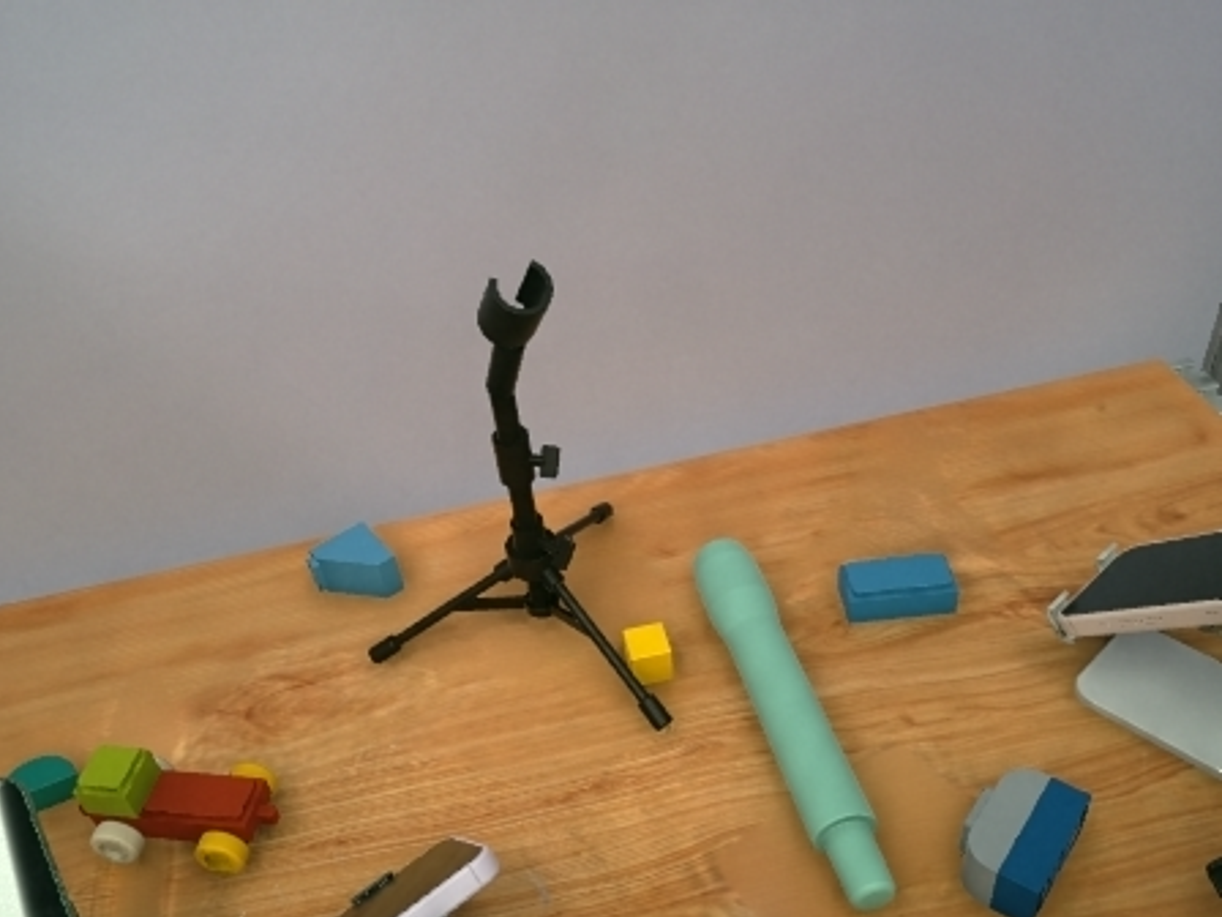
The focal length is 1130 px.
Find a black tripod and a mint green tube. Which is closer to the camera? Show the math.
Black tripod: pixel (527, 544), depth ≈ 65.6 cm
Mint green tube: pixel (825, 781), depth ≈ 56.5 cm
Comparison: 56.5 < 65.6
Closer to the camera: mint green tube
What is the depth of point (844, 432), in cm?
81.9
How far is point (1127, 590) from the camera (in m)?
0.573
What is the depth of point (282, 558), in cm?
80.7
